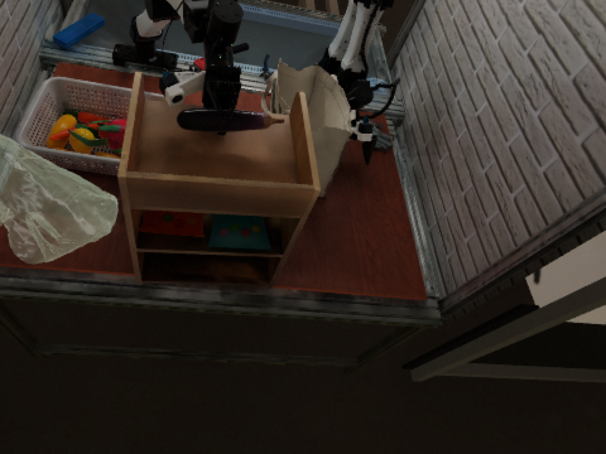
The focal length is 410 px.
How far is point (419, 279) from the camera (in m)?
1.12
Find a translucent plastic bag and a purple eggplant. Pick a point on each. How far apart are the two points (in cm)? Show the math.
Translucent plastic bag: at (33, 218), depth ≈ 87.2 cm
Purple eggplant: at (253, 120), depth ≈ 76.2 cm
Difference in the image plane ≈ 50.4 cm
Depth difference = 87.2 - 76.2 = 11.0 cm
Straight-line distance = sqrt(difference in the image plane^2 + depth difference^2) = sqrt(50.4^2 + 11.0^2) = 51.6 cm
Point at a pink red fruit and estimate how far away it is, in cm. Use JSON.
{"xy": [109, 133], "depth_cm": 106.0}
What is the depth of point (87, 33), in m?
1.36
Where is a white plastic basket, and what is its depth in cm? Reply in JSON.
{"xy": [48, 86], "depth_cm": 109.0}
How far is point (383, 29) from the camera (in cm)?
177.9
